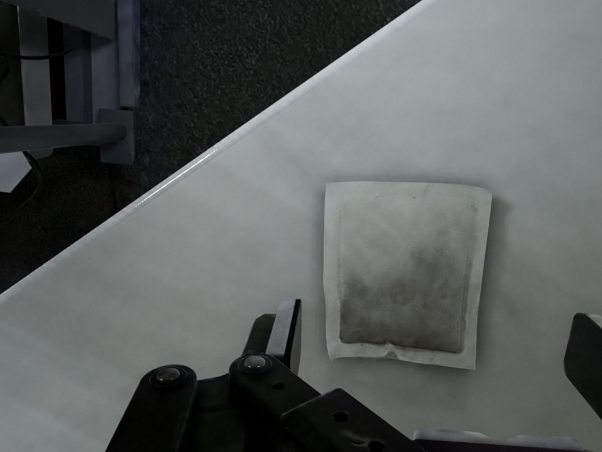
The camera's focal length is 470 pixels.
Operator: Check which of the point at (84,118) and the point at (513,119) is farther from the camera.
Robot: The point at (84,118)
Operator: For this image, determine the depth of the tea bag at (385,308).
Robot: 19 cm
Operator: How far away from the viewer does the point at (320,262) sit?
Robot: 20 cm
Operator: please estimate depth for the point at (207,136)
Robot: 109 cm
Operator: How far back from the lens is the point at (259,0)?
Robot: 101 cm
